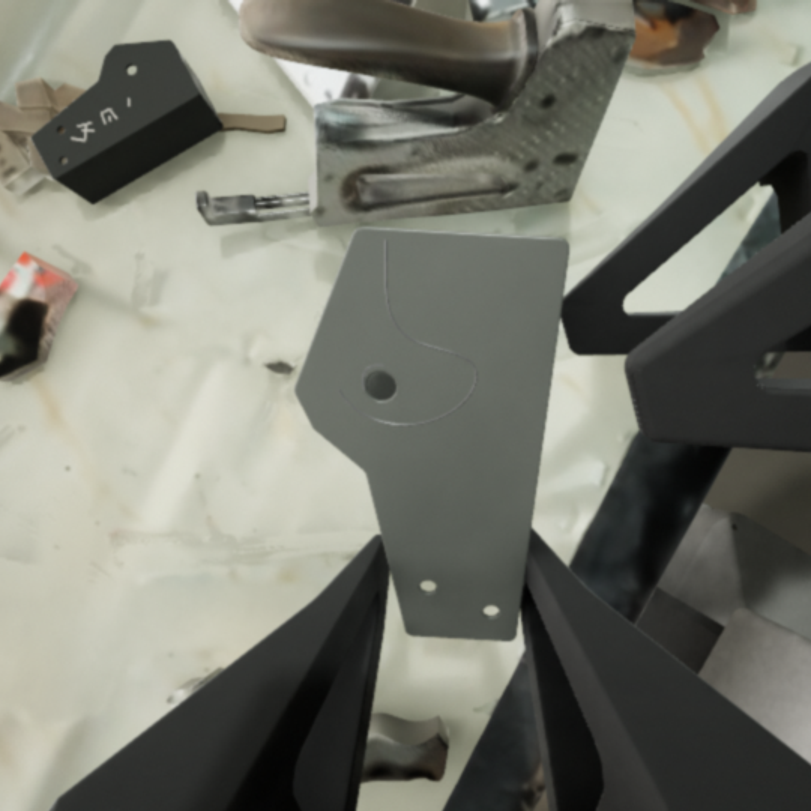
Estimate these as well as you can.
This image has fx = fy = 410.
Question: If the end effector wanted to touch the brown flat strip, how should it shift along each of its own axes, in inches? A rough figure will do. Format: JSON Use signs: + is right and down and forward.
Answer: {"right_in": -4, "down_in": -5, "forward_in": 9}

